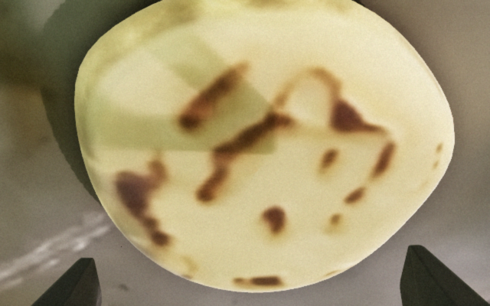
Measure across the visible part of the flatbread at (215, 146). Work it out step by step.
Actual size ~ 10.4 cm
Opposite edges: (79, 146), (454, 146)
Size in the image = 454 - 79 = 375 px
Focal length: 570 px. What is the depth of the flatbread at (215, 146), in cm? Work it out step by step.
Depth = focal length * actual size / size in the image = 570 * 10.4 / 375 = 15.8 cm
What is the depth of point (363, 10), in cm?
14.1
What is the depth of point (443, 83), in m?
0.17
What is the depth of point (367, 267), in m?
0.21
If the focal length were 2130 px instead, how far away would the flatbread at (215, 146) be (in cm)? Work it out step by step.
Depth = focal length * actual size / size in the image = 2130 * 10.4 / 375 = 59.1 cm
